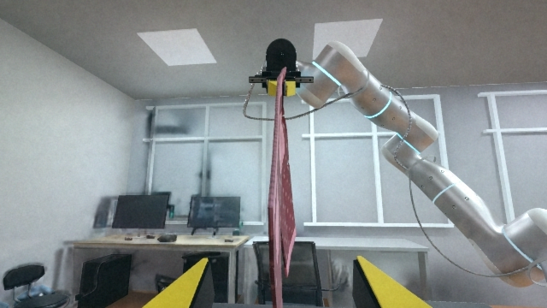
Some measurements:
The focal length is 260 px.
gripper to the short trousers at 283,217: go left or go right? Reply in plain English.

The side of the gripper that the short trousers at 283,217 is on is the right.

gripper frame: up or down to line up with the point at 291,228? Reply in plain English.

To aim directly at the point at 291,228, the end effector must shift, in its own frame, down.

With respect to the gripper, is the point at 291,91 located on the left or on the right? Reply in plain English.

The side of the gripper that the point at 291,91 is on is the right.

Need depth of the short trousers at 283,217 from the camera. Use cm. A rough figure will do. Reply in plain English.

The range from the camera to the short trousers at 283,217 is 44 cm.

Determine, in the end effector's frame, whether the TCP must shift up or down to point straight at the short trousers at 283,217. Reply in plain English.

To aim directly at the short trousers at 283,217, the end effector must shift, in its own frame, down.

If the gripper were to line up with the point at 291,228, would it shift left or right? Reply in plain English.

With the gripper as reference, the point at 291,228 sits to the right.

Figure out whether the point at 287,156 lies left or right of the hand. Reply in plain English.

The point at 287,156 lies to the gripper's right.

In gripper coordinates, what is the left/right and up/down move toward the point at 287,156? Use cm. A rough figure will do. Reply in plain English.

In the gripper's frame, pointing the fingers straight at the point at 287,156 calls for a shift of 2 cm right and 4 cm down.

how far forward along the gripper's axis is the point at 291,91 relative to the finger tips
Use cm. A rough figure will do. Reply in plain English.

Only counting the approach direction, the point at 291,91 is forward of the fingertip plane by 39 cm.

